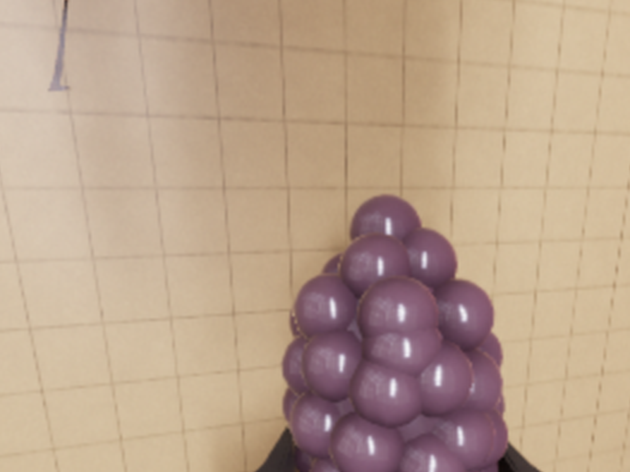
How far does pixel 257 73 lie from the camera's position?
212 mm

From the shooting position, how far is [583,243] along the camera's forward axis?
253 mm

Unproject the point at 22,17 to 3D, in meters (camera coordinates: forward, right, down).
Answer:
(0.194, -0.094, -0.064)

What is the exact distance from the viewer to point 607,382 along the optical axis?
26.2cm

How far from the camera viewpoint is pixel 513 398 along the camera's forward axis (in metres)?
0.248

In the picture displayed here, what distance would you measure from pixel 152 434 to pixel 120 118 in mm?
125

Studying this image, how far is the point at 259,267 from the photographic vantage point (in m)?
0.214

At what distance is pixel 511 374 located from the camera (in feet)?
0.808

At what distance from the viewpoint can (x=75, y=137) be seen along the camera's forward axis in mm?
197

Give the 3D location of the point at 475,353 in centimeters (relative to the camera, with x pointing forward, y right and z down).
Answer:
(12.5, 4.3, 3.3)

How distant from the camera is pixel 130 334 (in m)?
0.202

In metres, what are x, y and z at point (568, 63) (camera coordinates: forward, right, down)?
(0.246, 0.119, -0.071)

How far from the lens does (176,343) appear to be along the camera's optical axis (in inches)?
8.11
